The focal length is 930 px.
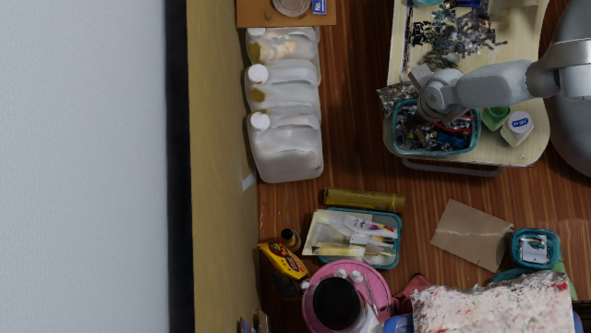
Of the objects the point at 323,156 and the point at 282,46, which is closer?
the point at 282,46

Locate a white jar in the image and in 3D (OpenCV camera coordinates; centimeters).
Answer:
(508, 136), at (52.4, -7.4, 229.2)

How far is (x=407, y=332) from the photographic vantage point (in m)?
2.24

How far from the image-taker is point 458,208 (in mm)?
2581

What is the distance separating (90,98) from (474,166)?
5.372 ft

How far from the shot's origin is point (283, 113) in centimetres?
238.9

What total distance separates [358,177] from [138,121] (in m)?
1.27

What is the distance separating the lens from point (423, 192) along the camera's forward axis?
8.541 ft

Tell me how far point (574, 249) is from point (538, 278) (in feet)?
1.23

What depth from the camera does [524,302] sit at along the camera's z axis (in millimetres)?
2184

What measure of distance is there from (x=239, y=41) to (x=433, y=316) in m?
0.88

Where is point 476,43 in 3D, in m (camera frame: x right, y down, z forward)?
(0.469, -0.318, 2.419)

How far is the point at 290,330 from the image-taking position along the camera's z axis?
252.4 centimetres

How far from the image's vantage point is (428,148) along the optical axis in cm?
230.7

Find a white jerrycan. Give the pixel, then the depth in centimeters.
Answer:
(285, 148), 237.9 centimeters

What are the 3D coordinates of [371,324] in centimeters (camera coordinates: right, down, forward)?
(19.0, 39.2, 231.8)

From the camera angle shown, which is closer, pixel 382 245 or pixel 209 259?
pixel 209 259

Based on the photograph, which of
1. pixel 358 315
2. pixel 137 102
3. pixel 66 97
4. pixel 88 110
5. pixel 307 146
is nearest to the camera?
pixel 66 97

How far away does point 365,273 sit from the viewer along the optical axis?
2.36m
